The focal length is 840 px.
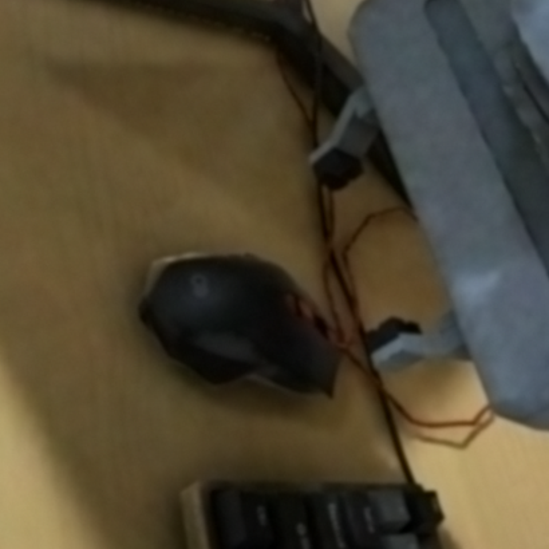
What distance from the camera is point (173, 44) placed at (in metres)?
0.518

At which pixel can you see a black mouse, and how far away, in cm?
[259, 311], 37.9 cm

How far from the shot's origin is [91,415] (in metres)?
0.336

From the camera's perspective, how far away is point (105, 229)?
0.392m

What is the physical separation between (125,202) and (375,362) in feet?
0.500

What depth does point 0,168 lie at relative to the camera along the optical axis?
0.366 metres

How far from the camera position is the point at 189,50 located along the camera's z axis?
528 millimetres

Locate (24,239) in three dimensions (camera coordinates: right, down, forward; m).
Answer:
(-0.106, -0.015, 0.356)

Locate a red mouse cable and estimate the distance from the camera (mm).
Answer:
(486,409), 518 mm

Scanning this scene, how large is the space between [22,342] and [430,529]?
20.1 cm

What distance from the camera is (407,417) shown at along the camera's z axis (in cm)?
47.2

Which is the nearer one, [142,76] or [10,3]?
[10,3]

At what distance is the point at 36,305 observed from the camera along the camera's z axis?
13.51 inches

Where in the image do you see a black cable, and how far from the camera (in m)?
[318,71], 0.592 m

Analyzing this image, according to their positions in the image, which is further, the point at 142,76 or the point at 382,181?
the point at 382,181

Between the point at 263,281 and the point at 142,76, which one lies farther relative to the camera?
the point at 142,76

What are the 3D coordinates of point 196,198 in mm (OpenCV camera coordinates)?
(-43, -41, 453)

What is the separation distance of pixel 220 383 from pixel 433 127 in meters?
0.145

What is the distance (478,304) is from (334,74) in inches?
13.77

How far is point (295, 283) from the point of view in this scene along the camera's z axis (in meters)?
0.425
